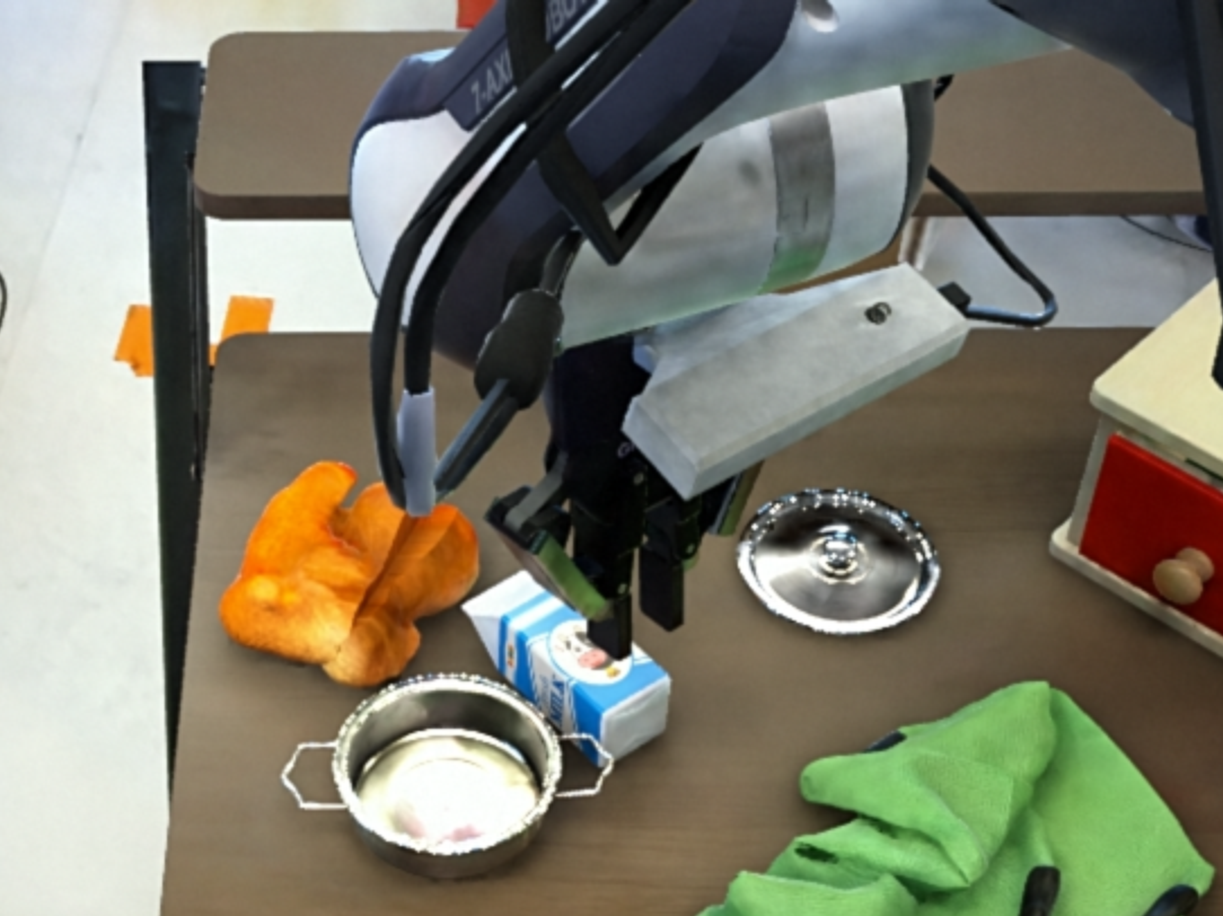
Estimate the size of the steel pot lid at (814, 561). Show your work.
Actual span ≈ 9.8 cm
Edge pixels: (737, 561), (938, 561)
Span in the image = 938 - 737 = 201 px
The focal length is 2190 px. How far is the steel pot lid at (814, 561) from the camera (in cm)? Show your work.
Depth = focal length * actual span / span in the image = 2190 * 9.8 / 201 = 106.8 cm
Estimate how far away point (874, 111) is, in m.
0.66
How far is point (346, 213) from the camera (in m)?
1.08
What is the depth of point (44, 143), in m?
2.49
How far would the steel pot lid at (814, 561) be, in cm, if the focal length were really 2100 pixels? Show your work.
Depth = focal length * actual span / span in the image = 2100 * 9.8 / 201 = 102.4 cm
